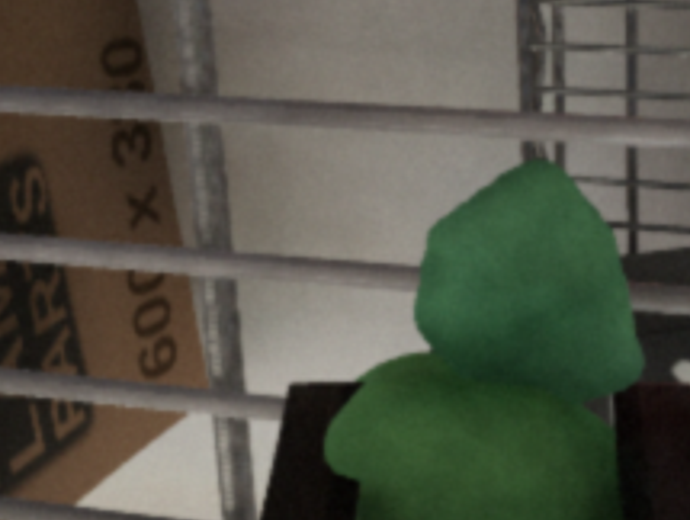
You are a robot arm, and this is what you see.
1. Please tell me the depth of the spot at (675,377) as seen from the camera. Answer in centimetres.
73.9
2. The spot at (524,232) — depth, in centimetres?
14.9
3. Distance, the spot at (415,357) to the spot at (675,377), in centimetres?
58.5
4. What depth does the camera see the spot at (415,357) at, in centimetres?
16.9
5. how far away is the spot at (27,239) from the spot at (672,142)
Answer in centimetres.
9.1
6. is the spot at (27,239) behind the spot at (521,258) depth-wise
Yes.
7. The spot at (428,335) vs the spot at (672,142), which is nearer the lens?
spot at (428,335)
